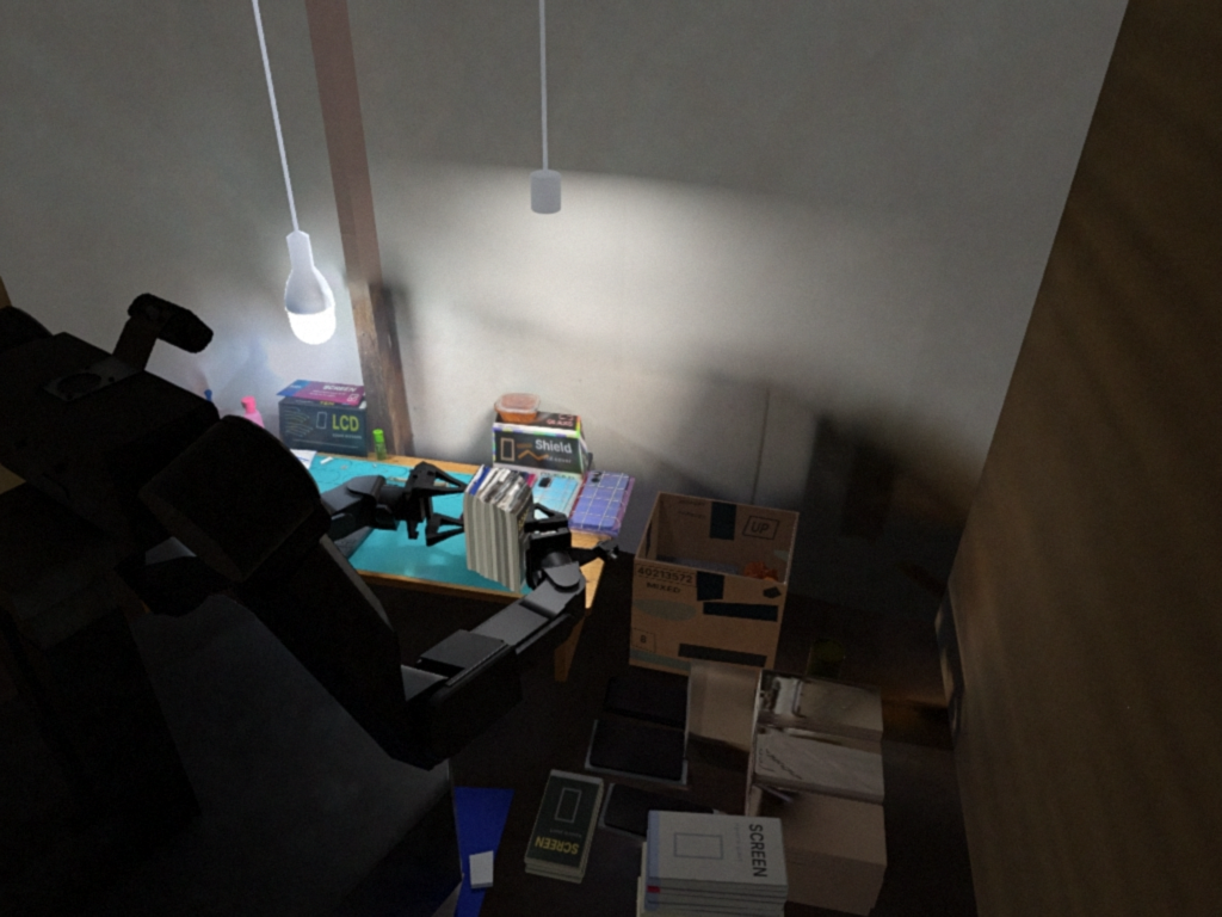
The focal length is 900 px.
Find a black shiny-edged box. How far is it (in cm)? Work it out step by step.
Position in the image: (563, 439)
Opposite edges: (493, 440), (587, 449)
Apparent size = sqrt((587 - 493)^2 + (449 - 440)^2) = 94 px
Real size: about 18.0 cm
Depth = focal length * real size / apparent size = 900 * 18.0 / 94 = 172.3 cm
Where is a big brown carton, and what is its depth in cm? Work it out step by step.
Position in the image: (671, 603)
Opposite edges: (633, 576), (785, 601)
Apparent size = sqrt((785 - 633)^2 + (601 - 576)^2) = 154 px
Real size: about 25.9 cm
Depth = focal length * real size / apparent size = 900 * 25.9 / 154 = 151.4 cm
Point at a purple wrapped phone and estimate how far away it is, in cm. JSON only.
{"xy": [609, 493], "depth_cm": 165.7}
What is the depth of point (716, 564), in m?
1.74
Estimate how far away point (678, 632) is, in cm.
159.6
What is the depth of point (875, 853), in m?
1.22
